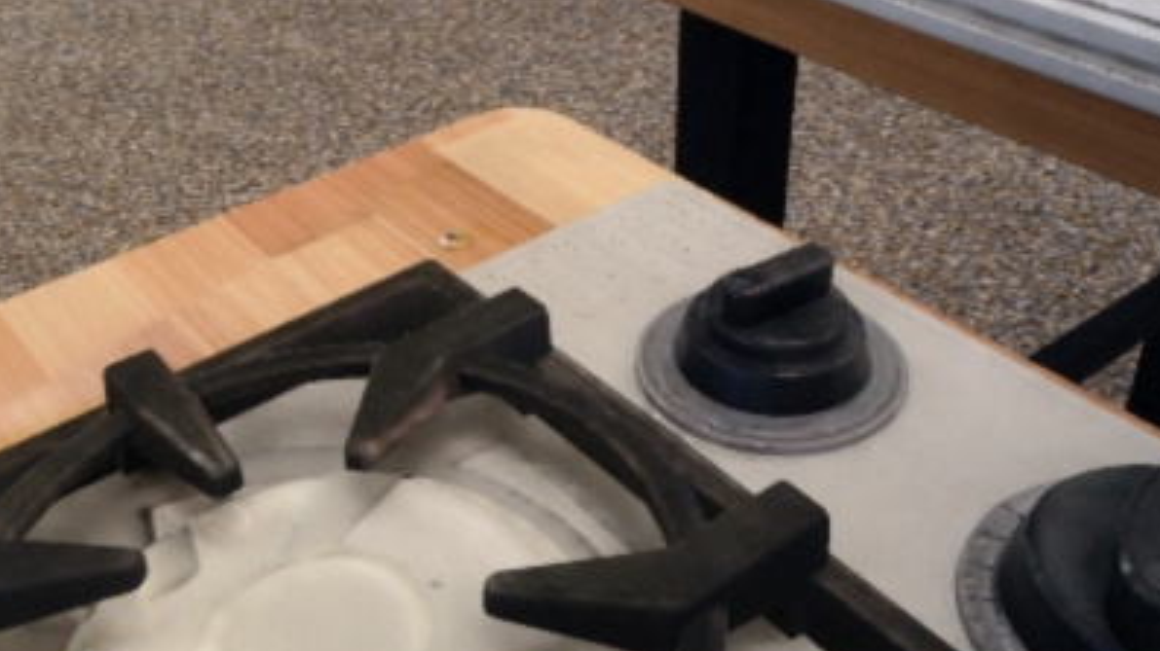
How far is the stove knob at column 775, row 316 from where the picture was taken?
a: 9.2 inches b: 5.4 inches c: 3.1 inches
a
will need to grip the stove knob at column 775, row 316, how wide is it
a: 0.7 inches b: 2.7 inches c: 1.4 inches
c
